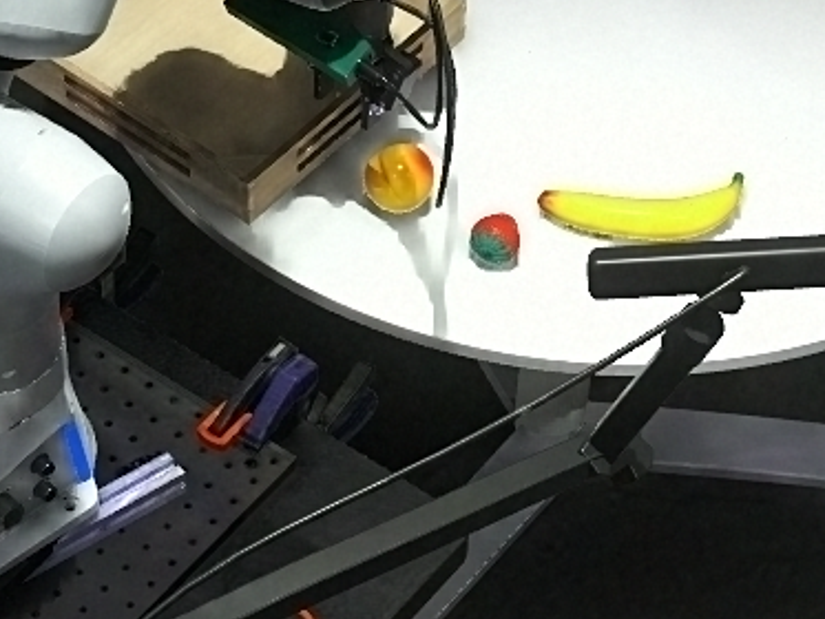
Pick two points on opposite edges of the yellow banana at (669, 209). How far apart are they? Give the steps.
Actual span: about 15.7 cm
Endpoints: (557, 220), (736, 203)
Apparent span = sqrt((736 - 557)^2 + (220 - 203)^2) = 180 px
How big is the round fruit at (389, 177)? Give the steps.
Actual span: about 6.1 cm
Endpoints: (362, 177), (432, 177)
Apparent span = 432 - 362 = 70 px
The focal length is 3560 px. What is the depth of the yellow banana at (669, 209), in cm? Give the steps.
Distance from the camera = focal length * actual span / apparent span = 3560 * 15.7 / 180 = 310.5 cm
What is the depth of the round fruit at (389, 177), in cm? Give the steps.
Distance from the camera = focal length * actual span / apparent span = 3560 * 6.1 / 70 = 310.2 cm
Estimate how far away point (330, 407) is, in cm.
293.2
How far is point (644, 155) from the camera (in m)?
3.18
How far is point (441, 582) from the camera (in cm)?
279.2
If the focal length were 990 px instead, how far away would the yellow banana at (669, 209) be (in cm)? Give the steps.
Distance from the camera = focal length * actual span / apparent span = 990 * 15.7 / 180 = 86.3 cm
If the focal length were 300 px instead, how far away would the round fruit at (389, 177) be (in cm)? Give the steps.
Distance from the camera = focal length * actual span / apparent span = 300 * 6.1 / 70 = 26.1 cm
